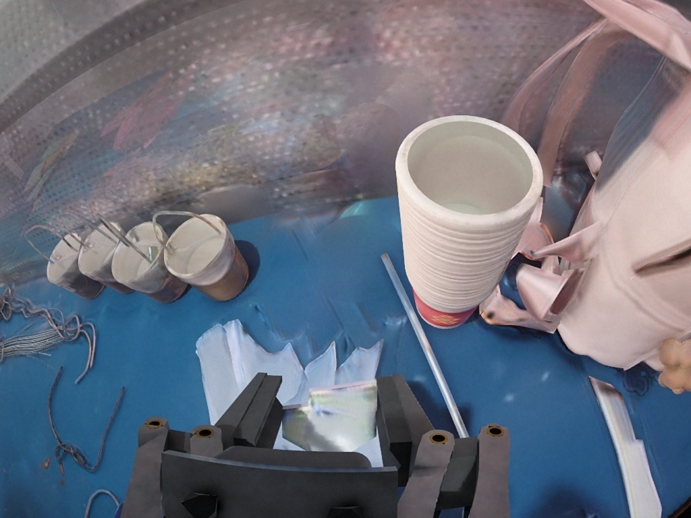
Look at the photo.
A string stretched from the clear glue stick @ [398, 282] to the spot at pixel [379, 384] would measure one hundred seventy-one millimetres.
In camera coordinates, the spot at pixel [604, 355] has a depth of two hundred twenty-three millimetres.
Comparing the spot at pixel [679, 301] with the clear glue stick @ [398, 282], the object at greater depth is the clear glue stick @ [398, 282].
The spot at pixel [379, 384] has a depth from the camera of one hundred forty-six millimetres.
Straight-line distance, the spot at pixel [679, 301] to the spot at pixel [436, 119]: one hundred eighty-seven millimetres.
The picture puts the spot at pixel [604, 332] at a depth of two hundred one millimetres.
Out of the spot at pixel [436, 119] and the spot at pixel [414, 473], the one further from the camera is the spot at pixel [436, 119].
